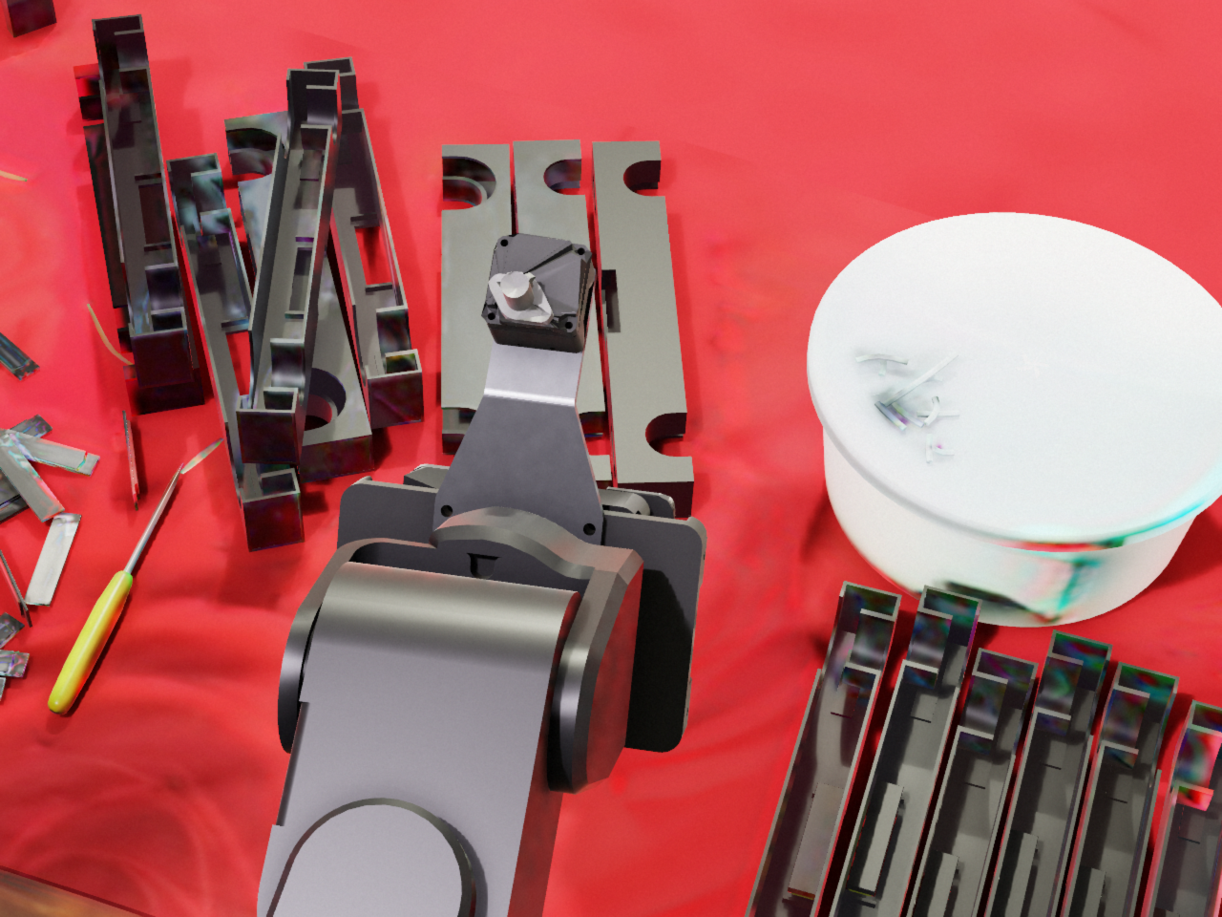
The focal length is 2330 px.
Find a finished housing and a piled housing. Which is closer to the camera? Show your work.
Finished housing: pixel (1060, 681), depth: about 82.4 cm
Piled housing: pixel (131, 91), depth: about 98.8 cm
Compare the depths: 82.4 < 98.8
Closer to the camera: finished housing
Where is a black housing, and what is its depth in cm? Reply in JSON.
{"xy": [547, 205], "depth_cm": 97.2}
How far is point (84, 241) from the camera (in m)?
0.982
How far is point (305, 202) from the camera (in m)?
0.956
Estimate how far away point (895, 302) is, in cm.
87.4
